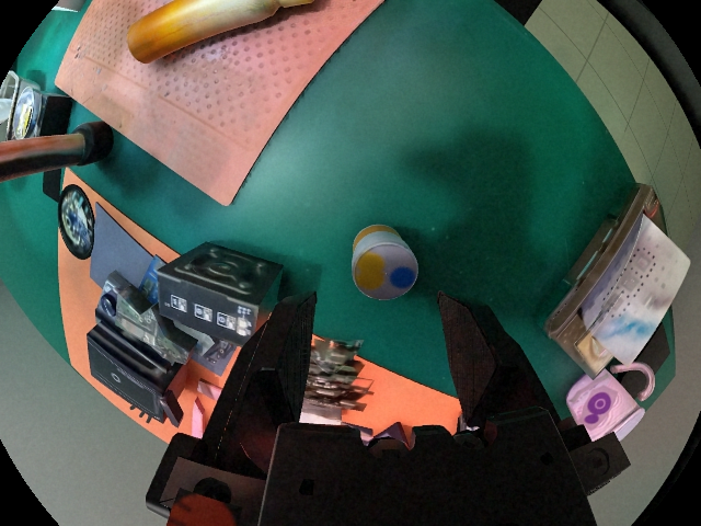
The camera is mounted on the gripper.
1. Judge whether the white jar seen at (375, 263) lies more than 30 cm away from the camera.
No.
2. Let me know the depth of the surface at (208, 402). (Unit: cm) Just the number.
23.0
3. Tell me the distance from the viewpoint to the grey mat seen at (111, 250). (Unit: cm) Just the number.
16.6
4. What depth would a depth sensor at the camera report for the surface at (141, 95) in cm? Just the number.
12.4
